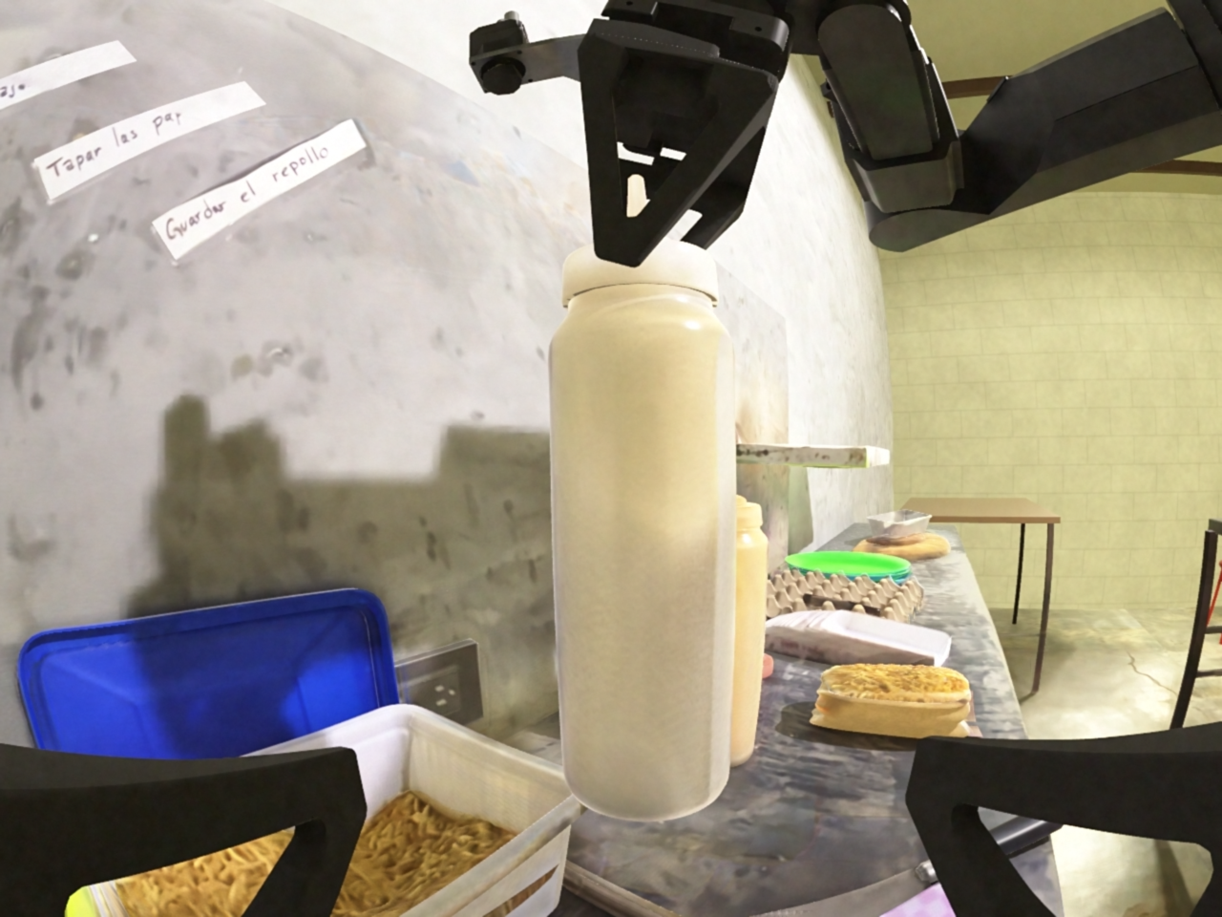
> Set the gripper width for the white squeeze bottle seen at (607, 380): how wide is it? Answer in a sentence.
The white squeeze bottle seen at (607, 380) is roughly 6.1 cm across.
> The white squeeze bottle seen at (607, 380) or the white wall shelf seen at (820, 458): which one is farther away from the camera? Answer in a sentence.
Between the white squeeze bottle seen at (607, 380) and the white wall shelf seen at (820, 458), the one lying at greater depth is the white wall shelf.
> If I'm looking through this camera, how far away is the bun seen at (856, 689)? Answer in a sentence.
The bun seen at (856, 689) has a depth from the camera of 43.9 cm.
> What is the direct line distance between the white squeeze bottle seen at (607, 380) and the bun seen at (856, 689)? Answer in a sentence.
The white squeeze bottle seen at (607, 380) and the bun seen at (856, 689) sit about 43.6 cm from each other.
